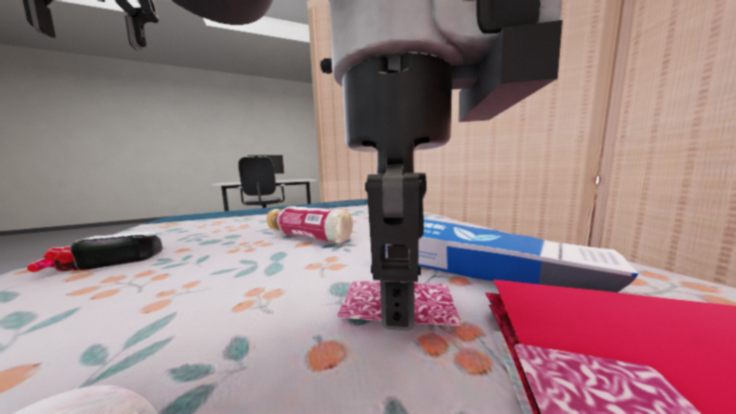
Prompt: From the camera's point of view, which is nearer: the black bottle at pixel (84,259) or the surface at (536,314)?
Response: Going with the surface at (536,314).

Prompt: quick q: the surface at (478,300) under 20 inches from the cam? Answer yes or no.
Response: Yes.

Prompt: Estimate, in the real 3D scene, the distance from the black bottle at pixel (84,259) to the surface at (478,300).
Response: The distance is about 18.6 inches.

